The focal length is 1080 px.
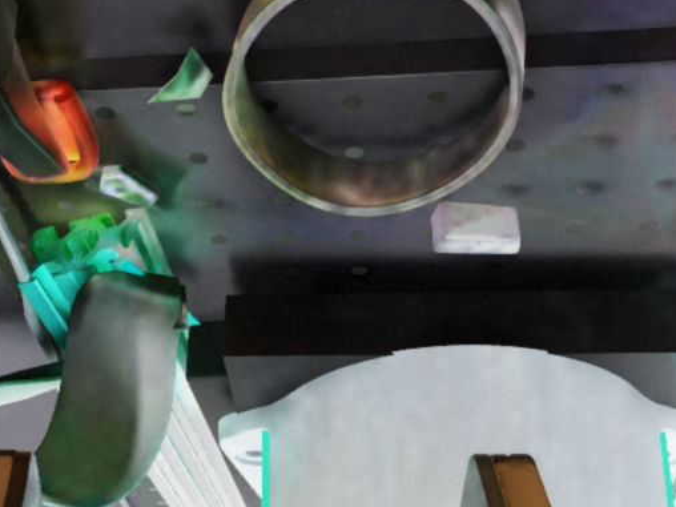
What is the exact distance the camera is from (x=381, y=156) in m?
0.352

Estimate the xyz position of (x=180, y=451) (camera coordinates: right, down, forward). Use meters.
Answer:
(-0.077, 0.096, 0.521)

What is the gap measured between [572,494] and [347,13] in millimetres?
174

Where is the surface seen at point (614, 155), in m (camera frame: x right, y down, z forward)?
(0.088, -0.031, 0.353)

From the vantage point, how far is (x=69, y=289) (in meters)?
0.377

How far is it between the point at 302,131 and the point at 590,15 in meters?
0.091

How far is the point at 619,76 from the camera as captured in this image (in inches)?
12.61

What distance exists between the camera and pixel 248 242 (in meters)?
0.397

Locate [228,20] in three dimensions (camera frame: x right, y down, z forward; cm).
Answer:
(-3.2, -6.8, 31.4)

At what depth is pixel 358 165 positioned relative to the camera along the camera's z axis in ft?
1.105

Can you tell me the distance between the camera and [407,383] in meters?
0.373

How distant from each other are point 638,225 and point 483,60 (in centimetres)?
10.6

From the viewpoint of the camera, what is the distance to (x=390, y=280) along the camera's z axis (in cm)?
42.2

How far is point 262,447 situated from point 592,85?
183 millimetres

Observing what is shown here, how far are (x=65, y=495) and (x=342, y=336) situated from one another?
0.109m

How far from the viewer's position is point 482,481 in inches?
4.97

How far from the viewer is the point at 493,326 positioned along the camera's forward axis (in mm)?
382
